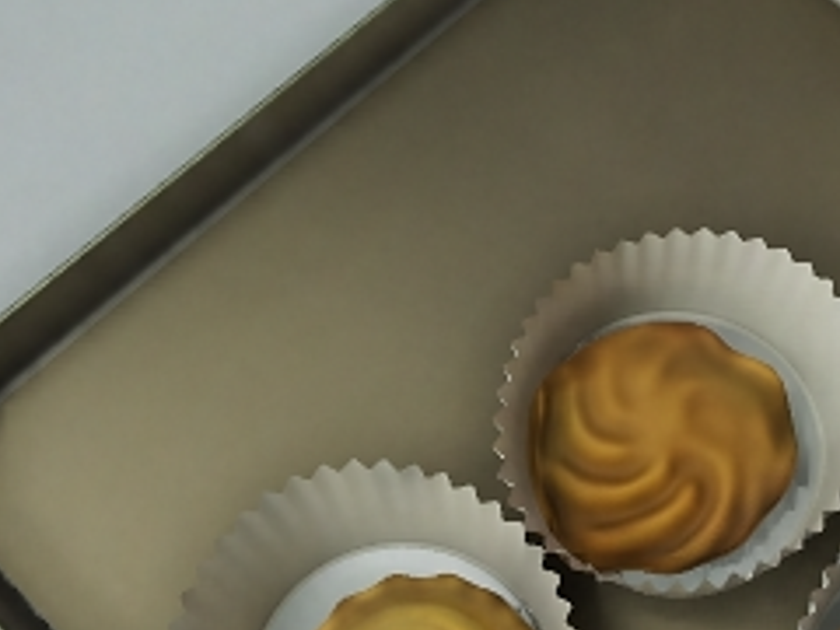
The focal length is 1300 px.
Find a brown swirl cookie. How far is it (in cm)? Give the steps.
Position in the image: (642, 428)
Edge pixels: (525, 448), (797, 448)
Size in pixels = 797 - 525 = 272 px
True size: about 4.3 cm
Depth = focal length * true size / size in pixels = 1300 * 4.3 / 272 = 20.6 cm
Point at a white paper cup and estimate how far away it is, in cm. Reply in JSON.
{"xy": [358, 547], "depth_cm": 20.9}
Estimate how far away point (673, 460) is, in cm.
20.1
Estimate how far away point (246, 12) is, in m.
0.248
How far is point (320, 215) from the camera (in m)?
0.232
